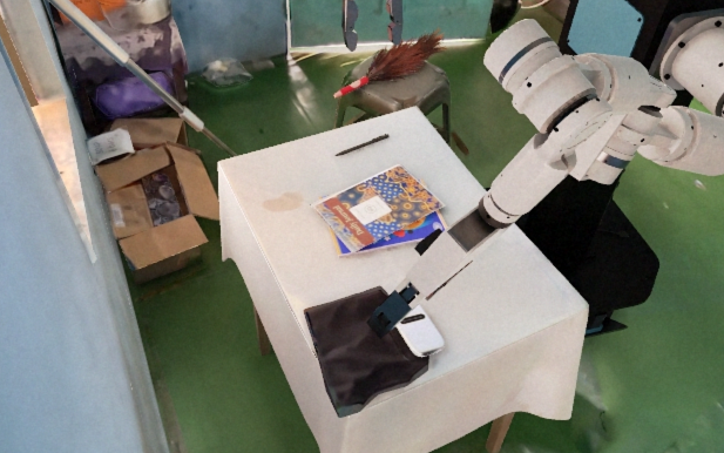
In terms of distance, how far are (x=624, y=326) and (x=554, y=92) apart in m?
1.40

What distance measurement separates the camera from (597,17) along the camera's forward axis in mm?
1360

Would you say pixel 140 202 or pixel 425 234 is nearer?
pixel 425 234

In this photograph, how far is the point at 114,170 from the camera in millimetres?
2051

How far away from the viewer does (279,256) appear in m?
1.19

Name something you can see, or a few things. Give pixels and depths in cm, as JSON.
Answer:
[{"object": "black folded cloth", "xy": [347, 363], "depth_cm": 101.8}, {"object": "brown feather duster", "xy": [401, 61], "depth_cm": 198.2}, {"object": "blue notebook", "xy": [408, 235], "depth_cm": 122.2}, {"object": "mop", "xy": [69, 13], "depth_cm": 151.8}, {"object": "white pocket router", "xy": [413, 329], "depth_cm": 106.1}, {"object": "open cardboard box", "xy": [183, 169], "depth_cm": 209.6}]

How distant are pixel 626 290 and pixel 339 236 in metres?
0.96

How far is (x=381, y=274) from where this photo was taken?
116.4 cm

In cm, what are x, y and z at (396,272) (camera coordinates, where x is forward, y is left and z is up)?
(116.7, -6.3, -8.6)

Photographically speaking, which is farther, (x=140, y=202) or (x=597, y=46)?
(x=140, y=202)

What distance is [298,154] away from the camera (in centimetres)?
138.8

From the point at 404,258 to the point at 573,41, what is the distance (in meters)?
0.69

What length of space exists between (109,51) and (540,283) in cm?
124.3

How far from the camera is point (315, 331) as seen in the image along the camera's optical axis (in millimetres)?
1065

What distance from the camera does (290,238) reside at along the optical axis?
1216 millimetres

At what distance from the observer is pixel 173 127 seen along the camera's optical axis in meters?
2.28

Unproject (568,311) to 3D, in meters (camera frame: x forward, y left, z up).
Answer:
(1.120, -0.363, -0.150)

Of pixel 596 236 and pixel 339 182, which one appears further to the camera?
pixel 596 236
